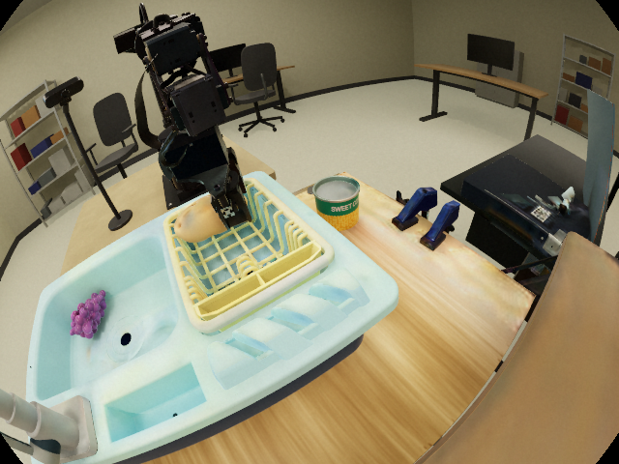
how about point [221, 285], is it farther than 60 centimetres from the camera
Format: JSON
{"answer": false}
How far is the purple grapes at [96, 311] from me, looking through this camera, in cm? Format: JSON
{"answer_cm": 22.7}
I'd like the distance from the camera to the gray faucet at [82, 403]. Give it in cm. Format: JSON
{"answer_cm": 10.6}
Does the gap between the lens and the yellow dish rack at [267, 279] exceed 40 centimetres? Format: JSON
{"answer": false}
dist the yellow dish rack at [267, 279] to point [85, 354], in cm? Format: JSON
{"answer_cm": 27.0}
Quick one: point [85, 354] nearer the lens than point [241, 155]? Format: JSON
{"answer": true}
closest to cam between point [577, 326] and point [117, 252]? Format: JSON
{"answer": "point [577, 326]"}
